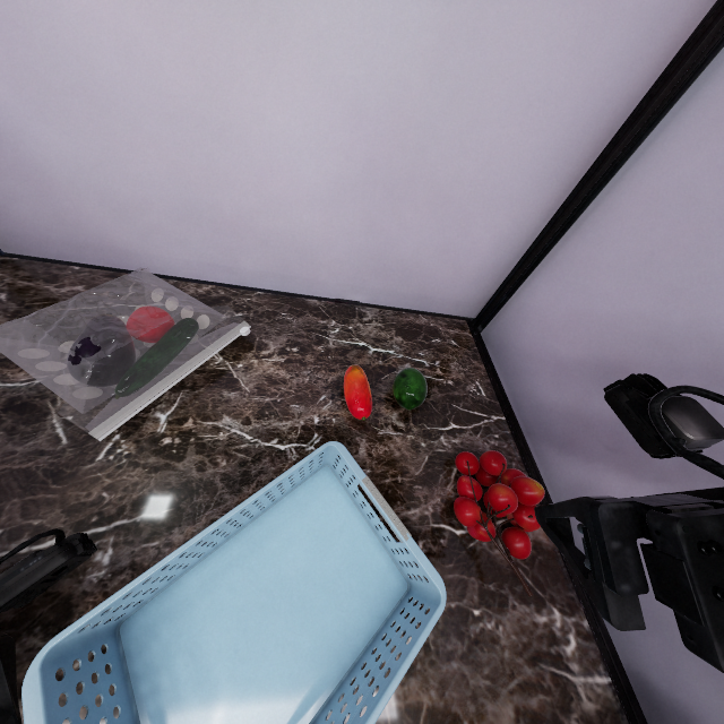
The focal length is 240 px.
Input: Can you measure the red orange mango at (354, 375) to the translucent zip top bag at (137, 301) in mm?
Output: 399 mm.
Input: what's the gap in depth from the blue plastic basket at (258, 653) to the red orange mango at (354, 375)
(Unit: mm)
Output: 186 mm.
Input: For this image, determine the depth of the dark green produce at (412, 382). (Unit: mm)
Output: 430 mm.
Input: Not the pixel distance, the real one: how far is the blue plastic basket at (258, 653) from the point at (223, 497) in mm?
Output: 167 mm.
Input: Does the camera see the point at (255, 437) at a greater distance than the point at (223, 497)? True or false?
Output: True.
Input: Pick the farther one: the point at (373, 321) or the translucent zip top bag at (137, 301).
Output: The point at (373, 321).
